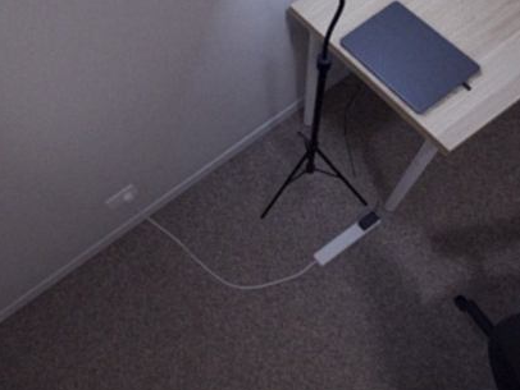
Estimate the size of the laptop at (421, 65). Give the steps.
Real size ≈ 29.9 cm
Endpoints: (368, 18), (450, 92)
Apparent size = √((450 - 368)² + (92 - 18)²) = 110 px
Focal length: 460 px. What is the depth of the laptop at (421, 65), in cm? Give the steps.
Depth = focal length × real size / apparent size = 460 × 29.9 / 110 = 125.0 cm
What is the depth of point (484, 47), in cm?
119.3
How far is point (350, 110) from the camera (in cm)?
198.7
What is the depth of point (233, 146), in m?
1.94
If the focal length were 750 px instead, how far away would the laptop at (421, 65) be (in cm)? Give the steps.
Depth = focal length × real size / apparent size = 750 × 29.9 / 110 = 203.9 cm
